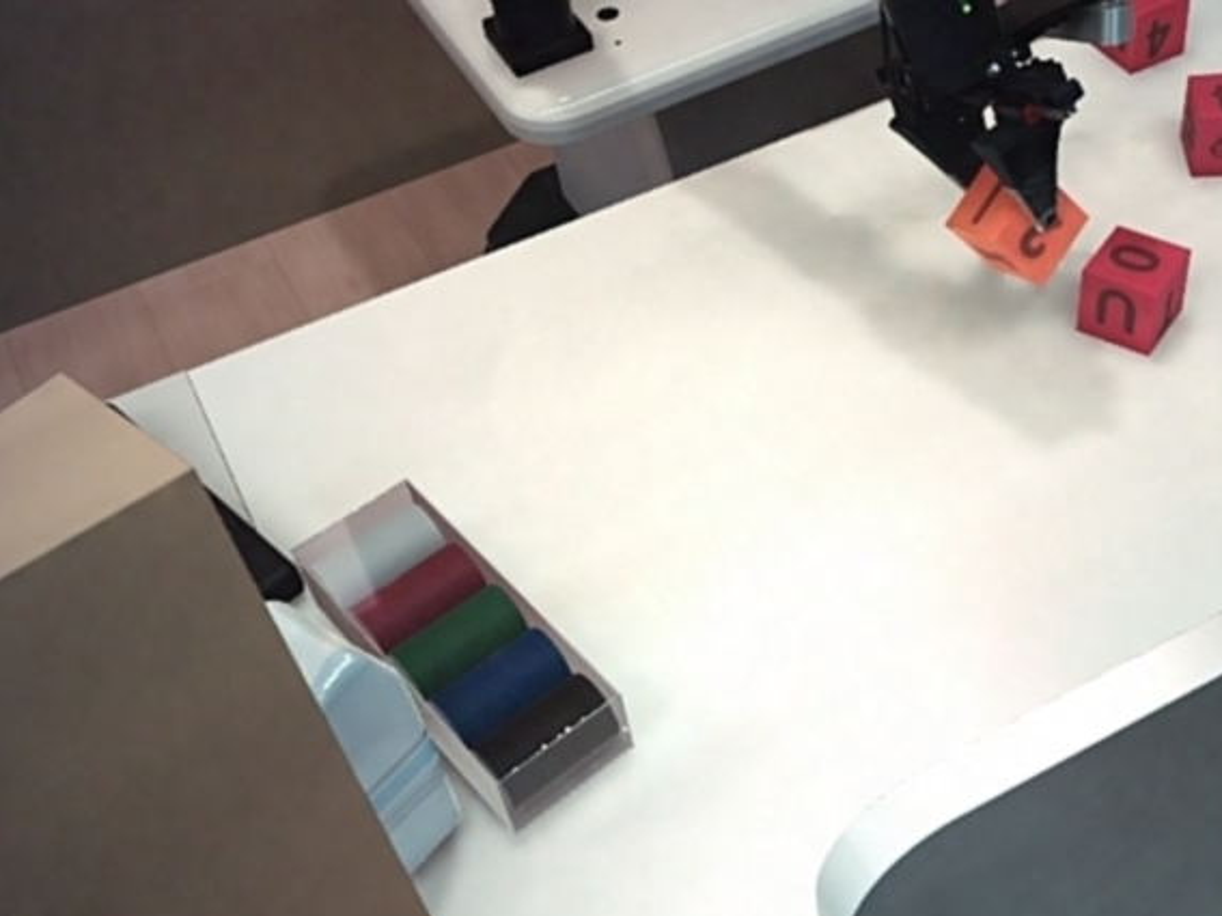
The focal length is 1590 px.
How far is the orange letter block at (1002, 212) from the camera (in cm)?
94.3
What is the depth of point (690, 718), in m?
0.83
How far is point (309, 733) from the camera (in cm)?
49.3
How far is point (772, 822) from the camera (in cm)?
78.5
